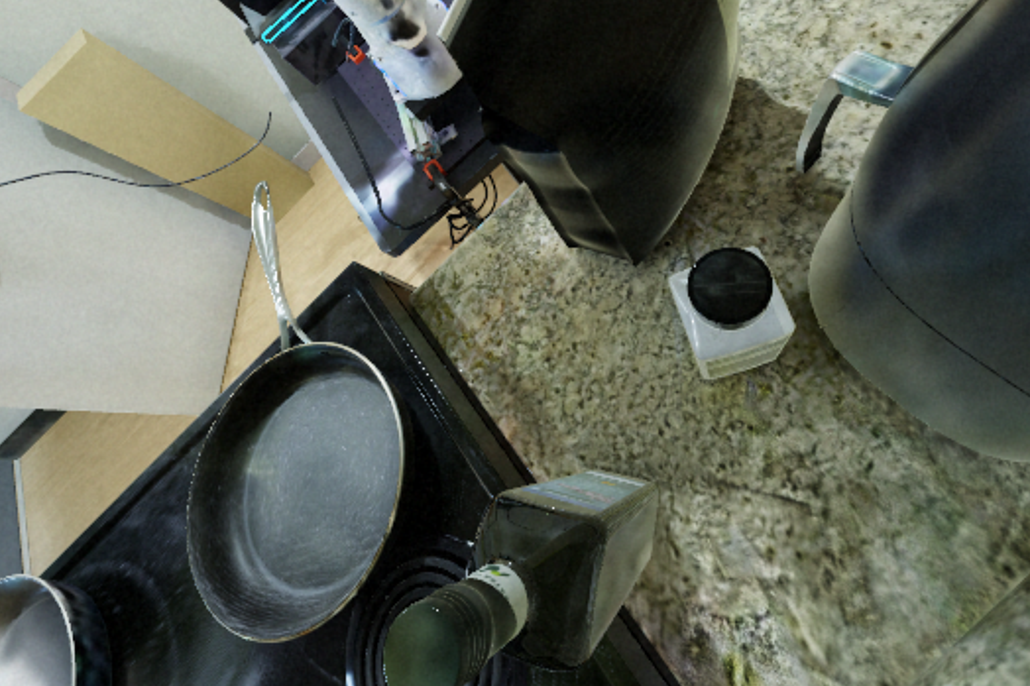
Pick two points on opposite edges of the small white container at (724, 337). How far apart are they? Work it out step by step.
Actual span: about 7.4 cm
Edges: (684, 328), (780, 290)
Span in the image = sqrt((780 - 684)^2 + (328 - 290)^2) = 103 px
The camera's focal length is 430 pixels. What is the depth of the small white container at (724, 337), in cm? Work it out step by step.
Depth = focal length * actual span / span in the image = 430 * 7.4 / 103 = 30.9 cm
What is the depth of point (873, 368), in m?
0.339
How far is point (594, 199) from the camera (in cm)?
39.1
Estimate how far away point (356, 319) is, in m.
0.538
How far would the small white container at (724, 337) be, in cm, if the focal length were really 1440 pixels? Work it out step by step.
Depth = focal length * actual span / span in the image = 1440 * 7.4 / 103 = 103.5 cm
